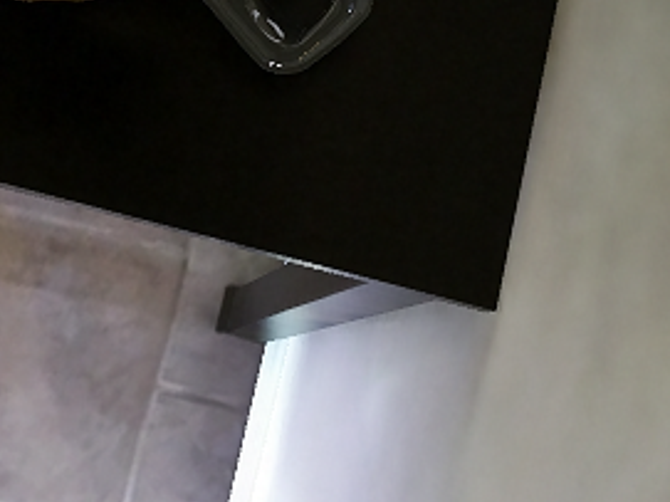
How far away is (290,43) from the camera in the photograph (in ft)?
2.658

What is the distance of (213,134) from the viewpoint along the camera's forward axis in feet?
2.701

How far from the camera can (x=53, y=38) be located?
31.78 inches

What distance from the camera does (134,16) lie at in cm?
82.0

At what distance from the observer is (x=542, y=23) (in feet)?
2.892

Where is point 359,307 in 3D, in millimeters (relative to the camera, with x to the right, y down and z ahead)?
(19, 44, 1074)

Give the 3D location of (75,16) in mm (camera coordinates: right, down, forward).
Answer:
(-154, -139, 812)

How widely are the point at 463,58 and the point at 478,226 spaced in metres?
0.107

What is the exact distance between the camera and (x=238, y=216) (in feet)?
2.695

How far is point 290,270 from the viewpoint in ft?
4.068

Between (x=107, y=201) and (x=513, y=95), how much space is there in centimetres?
26.4

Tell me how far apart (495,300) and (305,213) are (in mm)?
130

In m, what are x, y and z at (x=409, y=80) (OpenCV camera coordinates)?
(0.046, -0.107, 0.856)

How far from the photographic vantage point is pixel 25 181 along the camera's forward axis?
2.607ft

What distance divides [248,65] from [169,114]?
2.27 inches

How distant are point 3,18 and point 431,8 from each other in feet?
0.863

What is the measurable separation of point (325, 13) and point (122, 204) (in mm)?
162

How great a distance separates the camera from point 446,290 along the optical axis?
2.776 feet
